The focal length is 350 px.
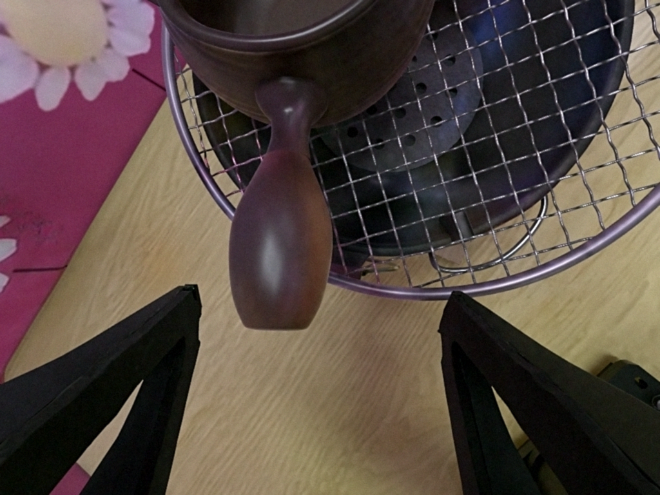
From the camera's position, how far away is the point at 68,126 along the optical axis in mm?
316

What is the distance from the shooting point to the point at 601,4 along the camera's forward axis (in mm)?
182

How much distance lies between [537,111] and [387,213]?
10.7cm

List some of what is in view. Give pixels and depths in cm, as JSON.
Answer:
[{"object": "grill rack", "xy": [599, 242], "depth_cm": 14.7}, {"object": "brown teapot", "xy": [328, 69], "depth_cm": 11.3}]

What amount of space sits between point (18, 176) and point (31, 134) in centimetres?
4.0

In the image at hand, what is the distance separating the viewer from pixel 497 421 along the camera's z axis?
8.2 cm

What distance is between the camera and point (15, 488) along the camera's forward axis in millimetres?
42

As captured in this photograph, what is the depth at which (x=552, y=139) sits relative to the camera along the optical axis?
195mm

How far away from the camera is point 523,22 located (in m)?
0.218

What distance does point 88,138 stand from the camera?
34.0 cm

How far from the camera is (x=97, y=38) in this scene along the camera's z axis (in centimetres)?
29.8

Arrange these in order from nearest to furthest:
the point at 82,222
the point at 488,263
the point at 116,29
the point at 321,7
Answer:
1. the point at 321,7
2. the point at 488,263
3. the point at 116,29
4. the point at 82,222

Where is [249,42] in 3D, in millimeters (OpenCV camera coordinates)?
(-22, -56, 96)

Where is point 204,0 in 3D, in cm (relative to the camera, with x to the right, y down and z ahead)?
(-5.8, -11.4, 16.2)

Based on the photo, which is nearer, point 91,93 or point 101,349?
point 101,349

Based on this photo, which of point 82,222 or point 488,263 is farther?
point 82,222

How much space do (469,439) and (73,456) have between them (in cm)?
7.6

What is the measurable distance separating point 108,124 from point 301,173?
33.6 cm
